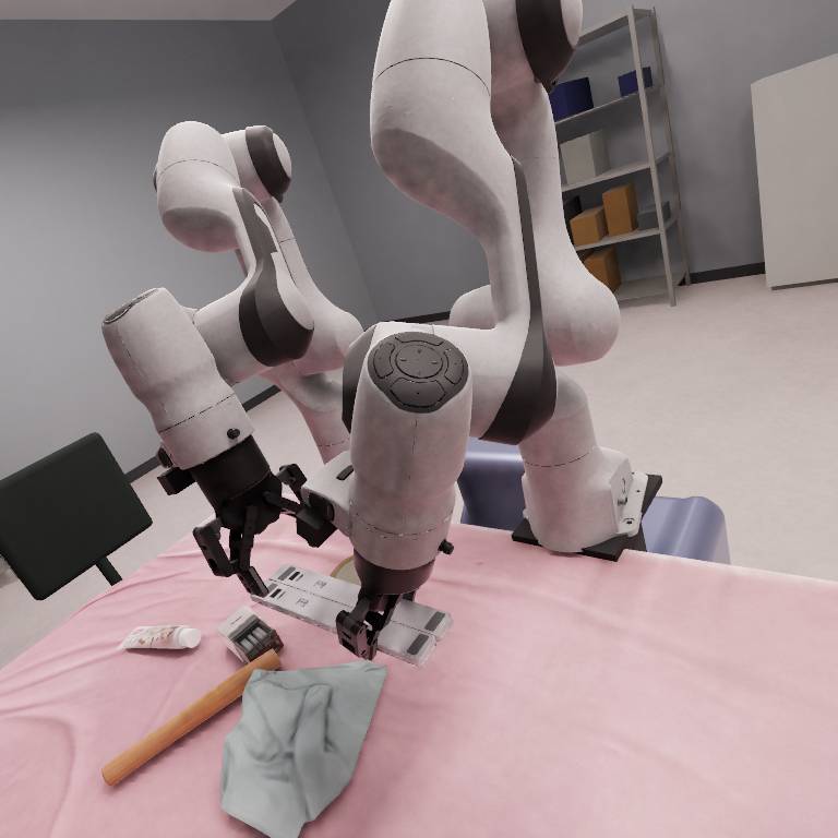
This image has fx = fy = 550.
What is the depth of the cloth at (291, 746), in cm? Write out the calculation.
Real size ≈ 20.6 cm
Endpoints: (263, 833), (319, 666)
Size in pixels = √((319 − 263)² + (833 − 666)²) = 176 px
Depth = focal length × real size ÷ size in pixels = 550 × 20.6 ÷ 176 = 64.4 cm
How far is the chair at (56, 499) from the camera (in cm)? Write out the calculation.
Real size ≈ 35.5 cm
Endpoints: (36, 461), (91, 566)
Size in pixels = √((91 − 36)² + (566 − 461)²) = 119 px
Depth = focal length × real size ÷ size in pixels = 550 × 35.5 ÷ 119 = 164.1 cm
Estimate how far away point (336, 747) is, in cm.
63.4
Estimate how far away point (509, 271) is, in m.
0.473
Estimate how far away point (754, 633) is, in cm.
60.6
